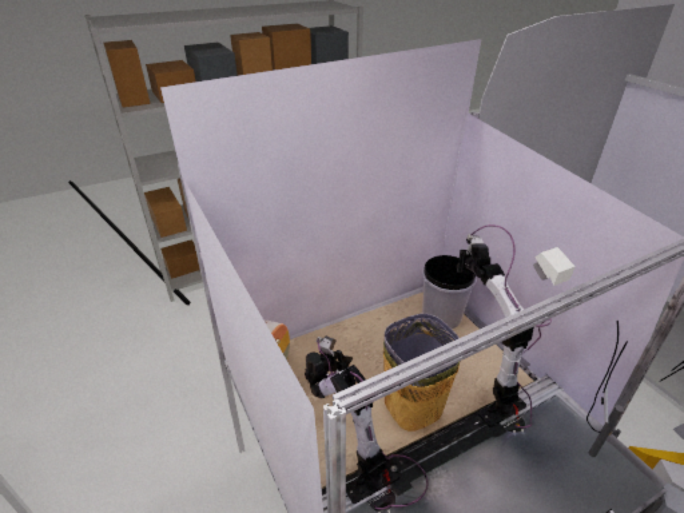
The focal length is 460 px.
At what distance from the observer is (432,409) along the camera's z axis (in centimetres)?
170.4

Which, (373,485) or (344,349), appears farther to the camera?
(344,349)

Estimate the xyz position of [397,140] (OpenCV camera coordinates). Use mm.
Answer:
(226, -472, 1864)

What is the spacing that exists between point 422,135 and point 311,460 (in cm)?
141.1

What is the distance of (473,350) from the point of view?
3.005 feet

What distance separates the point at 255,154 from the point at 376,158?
1.682 ft

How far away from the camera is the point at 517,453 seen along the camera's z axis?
1687 mm

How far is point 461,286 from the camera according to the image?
202.1 centimetres

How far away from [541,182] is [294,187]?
940mm

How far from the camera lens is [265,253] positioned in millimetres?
1858

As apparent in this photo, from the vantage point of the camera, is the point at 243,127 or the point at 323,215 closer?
the point at 243,127

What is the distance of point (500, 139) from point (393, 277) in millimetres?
837

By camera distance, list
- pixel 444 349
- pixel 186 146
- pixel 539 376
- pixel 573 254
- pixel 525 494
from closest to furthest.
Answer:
pixel 444 349
pixel 186 146
pixel 525 494
pixel 573 254
pixel 539 376

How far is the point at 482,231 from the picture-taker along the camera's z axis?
2.113m

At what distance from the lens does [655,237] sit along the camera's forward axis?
4.629 feet

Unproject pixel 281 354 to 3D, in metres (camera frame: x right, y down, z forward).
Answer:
(-0.118, 0.191, 0.888)

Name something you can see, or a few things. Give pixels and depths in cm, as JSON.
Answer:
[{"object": "grey bin", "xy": [448, 303], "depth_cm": 208.7}, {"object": "yellow basket", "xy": [406, 409], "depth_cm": 167.7}]

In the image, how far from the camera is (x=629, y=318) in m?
1.566
